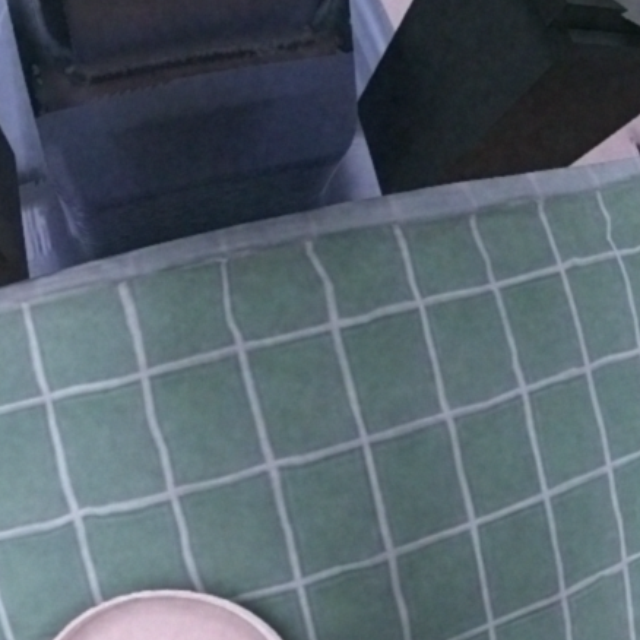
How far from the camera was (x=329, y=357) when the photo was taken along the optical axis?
0.828 ft

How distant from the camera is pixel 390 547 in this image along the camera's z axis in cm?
24.5

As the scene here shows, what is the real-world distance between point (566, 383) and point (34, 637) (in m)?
0.251

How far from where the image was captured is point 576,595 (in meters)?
0.261

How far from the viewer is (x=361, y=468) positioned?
0.248m

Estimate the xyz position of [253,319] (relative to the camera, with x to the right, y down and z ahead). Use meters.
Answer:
(-0.026, 0.000, 0.248)

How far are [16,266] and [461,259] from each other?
38.7 centimetres

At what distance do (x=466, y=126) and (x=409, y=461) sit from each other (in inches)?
11.83

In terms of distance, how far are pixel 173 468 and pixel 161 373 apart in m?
0.037

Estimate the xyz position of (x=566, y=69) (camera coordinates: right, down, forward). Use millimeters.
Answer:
(159, -154, 358)

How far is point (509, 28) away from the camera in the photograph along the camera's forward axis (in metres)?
0.378

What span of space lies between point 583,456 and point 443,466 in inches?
2.91

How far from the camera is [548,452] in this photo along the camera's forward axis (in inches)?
10.62

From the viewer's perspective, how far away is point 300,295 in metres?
0.254

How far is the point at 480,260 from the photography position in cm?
27.7

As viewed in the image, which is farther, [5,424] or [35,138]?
[35,138]

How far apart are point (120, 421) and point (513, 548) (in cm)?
17.6

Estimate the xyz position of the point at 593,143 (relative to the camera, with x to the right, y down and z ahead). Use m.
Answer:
(0.242, -0.151, 0.505)

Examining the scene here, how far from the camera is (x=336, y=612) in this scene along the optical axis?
0.235m
